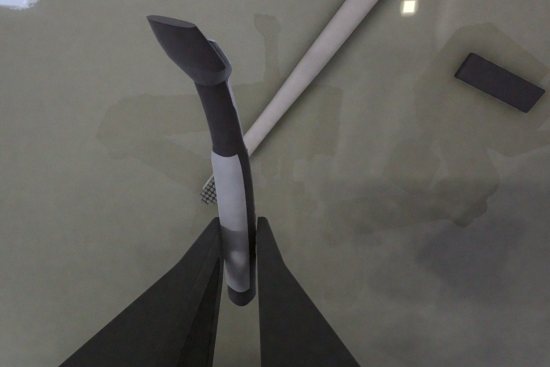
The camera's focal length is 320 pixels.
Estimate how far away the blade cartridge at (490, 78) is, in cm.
14.7
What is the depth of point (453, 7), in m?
0.136
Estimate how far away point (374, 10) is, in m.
0.139
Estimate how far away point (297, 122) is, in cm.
16.6
